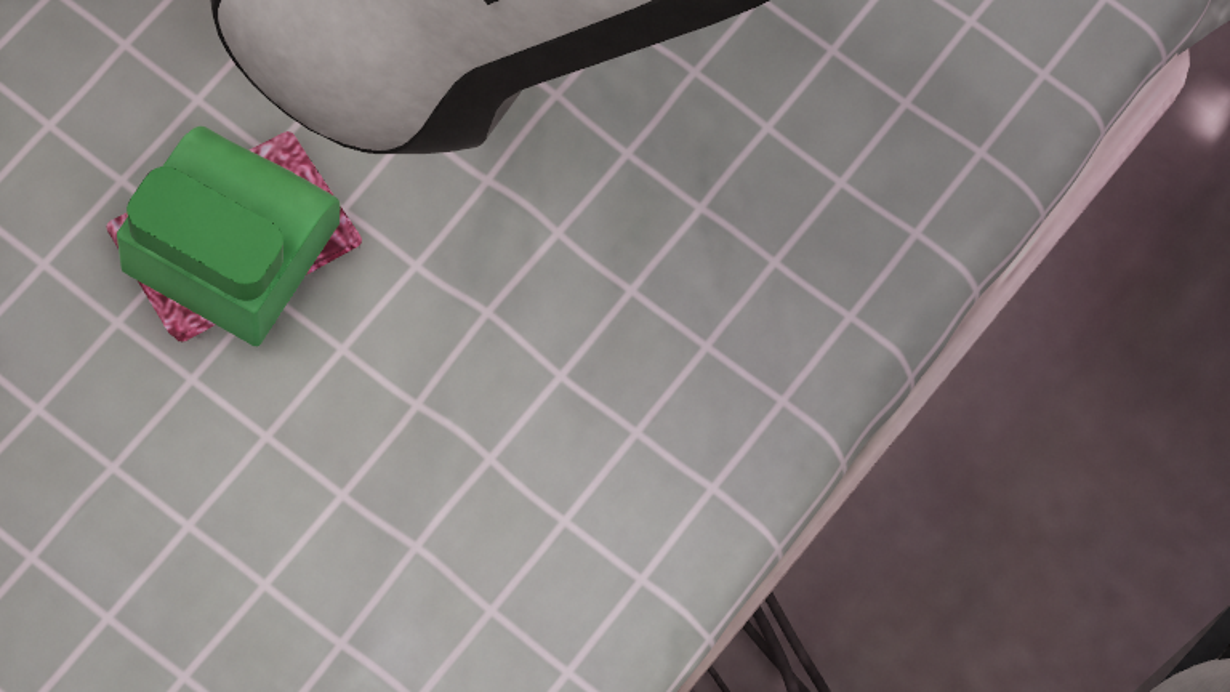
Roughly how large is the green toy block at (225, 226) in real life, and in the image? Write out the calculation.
Actual size ≈ 6.7 cm
Opposite edges: (181, 305), (264, 158)
Size in the image = √((264 - 181)² + (305 - 158)²) = 169 px
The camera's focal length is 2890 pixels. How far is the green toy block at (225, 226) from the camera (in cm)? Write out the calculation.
Depth = focal length × actual size / size in the image = 2890 × 6.7 / 169 = 114.6 cm
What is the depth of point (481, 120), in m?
0.785
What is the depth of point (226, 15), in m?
0.790
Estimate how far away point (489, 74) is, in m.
0.752
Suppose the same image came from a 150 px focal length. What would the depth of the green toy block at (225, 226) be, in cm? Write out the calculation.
Depth = focal length × actual size / size in the image = 150 × 6.7 / 169 = 5.9 cm
